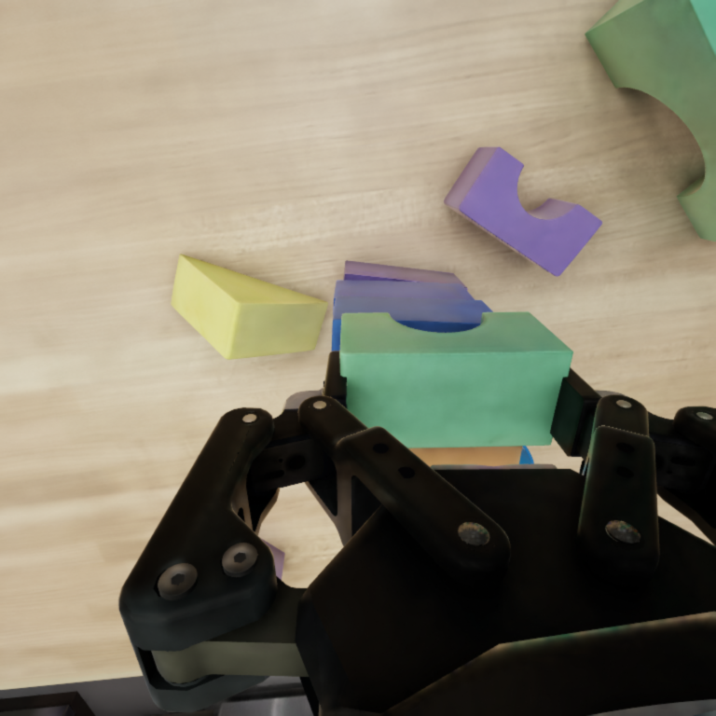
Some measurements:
[INFO] far object the smaller green arch near <471, 399> vs the spot at <284, 366>: The spot at <284, 366>.
[INFO] lens-to-yellow triangle near <256, 325> distance: 258 mm.
[INFO] the purple block near <397, 272> depth estimate: 268 mm.
